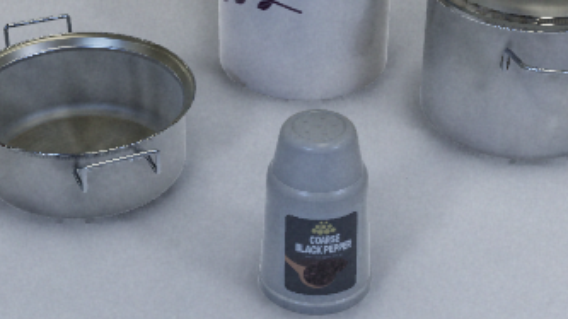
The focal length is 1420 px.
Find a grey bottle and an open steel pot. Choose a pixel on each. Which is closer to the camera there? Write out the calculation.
Grey bottle: pixel (321, 261), depth ≈ 52.8 cm
Open steel pot: pixel (116, 132), depth ≈ 64.5 cm
Compare the depths: 52.8 < 64.5
Closer to the camera: grey bottle
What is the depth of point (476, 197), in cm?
60.4
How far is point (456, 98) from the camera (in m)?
0.619
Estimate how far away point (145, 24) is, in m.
0.728
